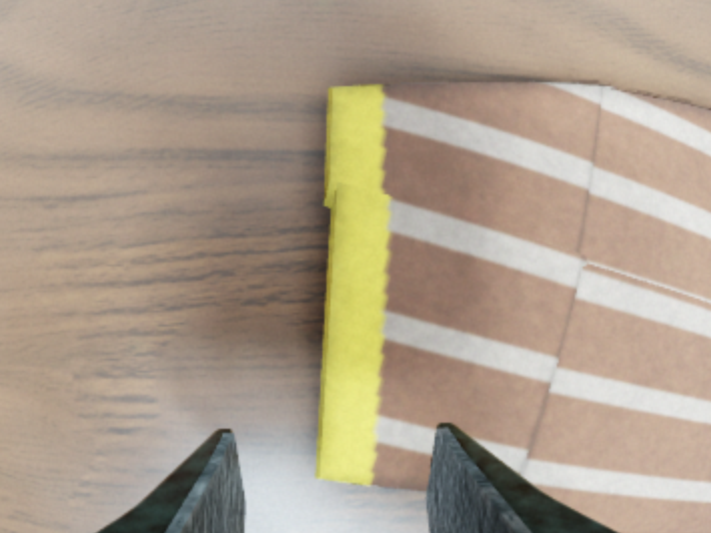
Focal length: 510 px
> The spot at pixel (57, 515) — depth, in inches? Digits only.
4.8
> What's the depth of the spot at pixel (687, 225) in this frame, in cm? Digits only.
13.0
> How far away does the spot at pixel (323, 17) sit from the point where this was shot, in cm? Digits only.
13.1
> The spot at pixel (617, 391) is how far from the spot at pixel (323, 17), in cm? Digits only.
13.3
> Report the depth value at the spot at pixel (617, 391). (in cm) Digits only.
12.8
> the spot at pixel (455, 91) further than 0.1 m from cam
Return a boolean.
True
